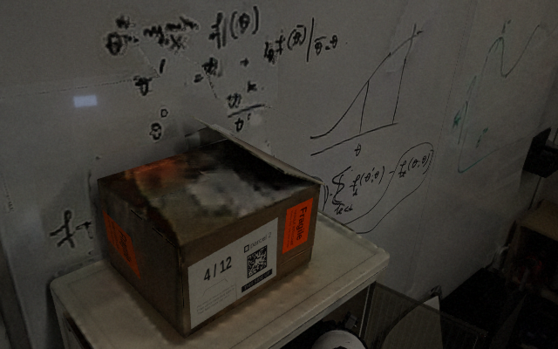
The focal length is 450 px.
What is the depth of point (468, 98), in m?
1.464
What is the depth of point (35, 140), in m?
0.613
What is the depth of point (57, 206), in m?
0.670
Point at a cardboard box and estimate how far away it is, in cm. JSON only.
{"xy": [158, 239], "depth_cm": 56.2}
